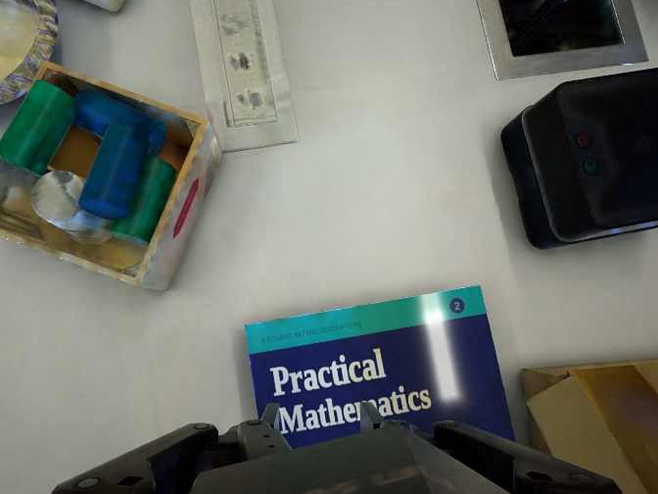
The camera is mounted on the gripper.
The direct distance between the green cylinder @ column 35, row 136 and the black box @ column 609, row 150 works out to 412 millimeters.
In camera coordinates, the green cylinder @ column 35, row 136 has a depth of 249 millimeters.
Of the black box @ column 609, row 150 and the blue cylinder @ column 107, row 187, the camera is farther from the black box.
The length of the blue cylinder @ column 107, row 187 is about 66 millimeters.
